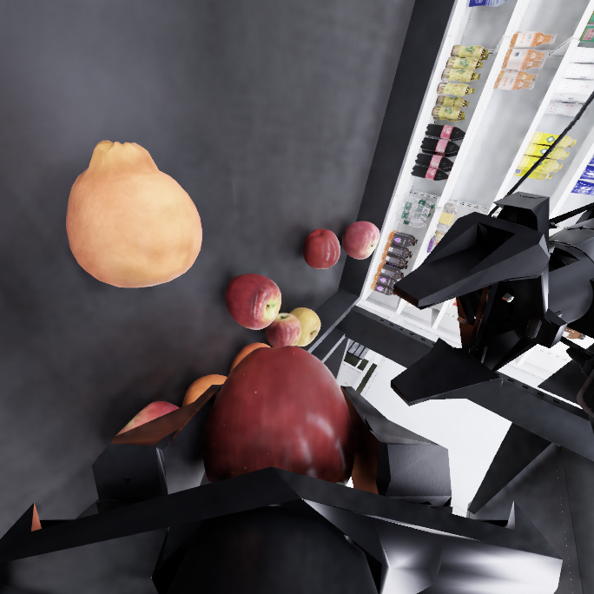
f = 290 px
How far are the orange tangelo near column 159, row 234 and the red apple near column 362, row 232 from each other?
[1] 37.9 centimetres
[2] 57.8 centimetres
[2]
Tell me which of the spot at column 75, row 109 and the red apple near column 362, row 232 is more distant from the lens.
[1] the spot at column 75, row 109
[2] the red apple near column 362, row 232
[2]
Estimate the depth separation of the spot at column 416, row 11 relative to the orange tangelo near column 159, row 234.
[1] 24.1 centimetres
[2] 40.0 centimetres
[2]
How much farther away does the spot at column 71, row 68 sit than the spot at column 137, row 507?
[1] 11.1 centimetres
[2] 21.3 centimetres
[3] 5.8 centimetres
[1]
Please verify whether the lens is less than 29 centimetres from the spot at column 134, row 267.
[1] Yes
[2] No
[1]
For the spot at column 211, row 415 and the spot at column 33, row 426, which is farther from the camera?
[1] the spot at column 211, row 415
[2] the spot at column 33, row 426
[2]
